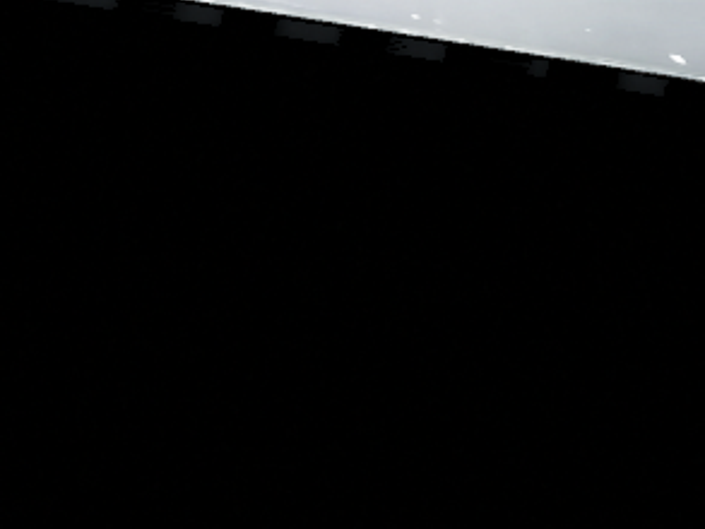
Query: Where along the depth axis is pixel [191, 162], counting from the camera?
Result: 3.54 m
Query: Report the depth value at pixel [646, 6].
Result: 3.62 m
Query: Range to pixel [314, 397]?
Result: 3.67 m
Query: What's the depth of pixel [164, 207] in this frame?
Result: 3.56 m
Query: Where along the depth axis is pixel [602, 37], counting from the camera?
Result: 3.57 m
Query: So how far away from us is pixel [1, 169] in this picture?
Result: 3.53 m
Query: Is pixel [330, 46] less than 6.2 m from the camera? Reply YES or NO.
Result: YES
